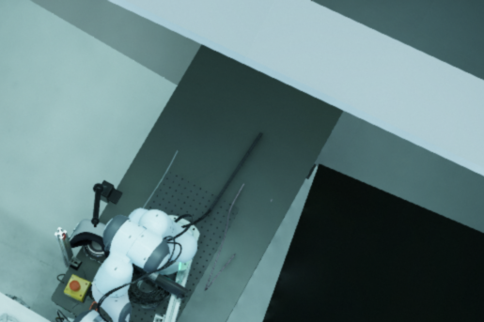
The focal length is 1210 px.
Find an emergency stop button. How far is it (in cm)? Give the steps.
Position in the image: (75, 283)
Opposite edges: (66, 283), (89, 294)
Apparent span = sqrt((89 - 66)^2 + (294 - 283)^2) = 25 px
Physical span ≈ 9.2 cm
Distance = focal length * physical span / apparent span = 1210 * 9.2 / 25 = 445.3 cm
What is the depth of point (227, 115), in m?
4.572
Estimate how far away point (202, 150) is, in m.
4.536
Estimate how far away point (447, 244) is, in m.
4.486
